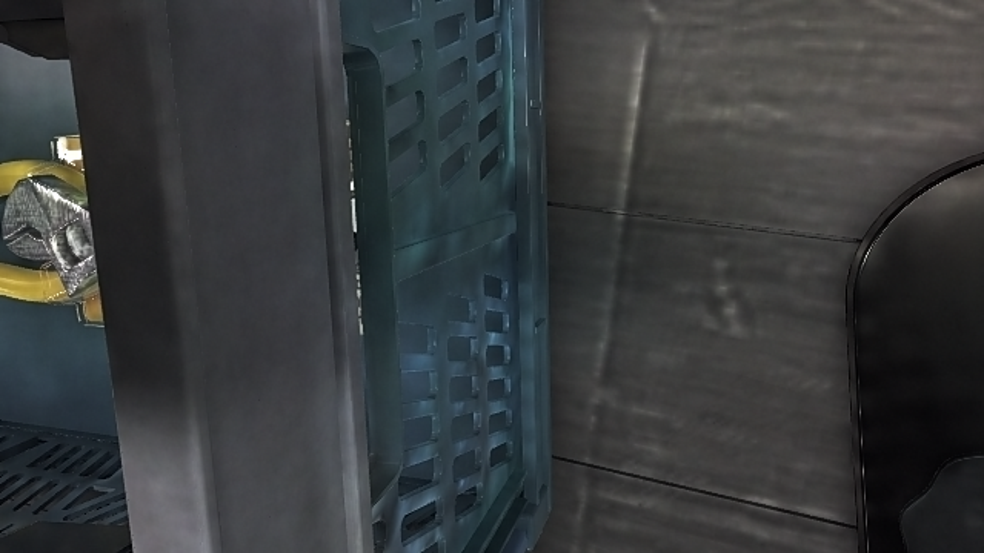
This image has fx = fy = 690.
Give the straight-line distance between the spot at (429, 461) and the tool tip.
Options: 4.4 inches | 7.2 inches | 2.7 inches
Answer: 4.4 inches
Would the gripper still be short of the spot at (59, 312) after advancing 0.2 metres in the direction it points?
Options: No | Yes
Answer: No
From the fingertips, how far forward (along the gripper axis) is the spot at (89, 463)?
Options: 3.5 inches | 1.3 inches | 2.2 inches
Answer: 3.5 inches
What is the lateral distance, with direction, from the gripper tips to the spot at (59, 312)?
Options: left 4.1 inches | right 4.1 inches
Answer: left 4.1 inches
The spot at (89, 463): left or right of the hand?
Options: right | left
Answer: left
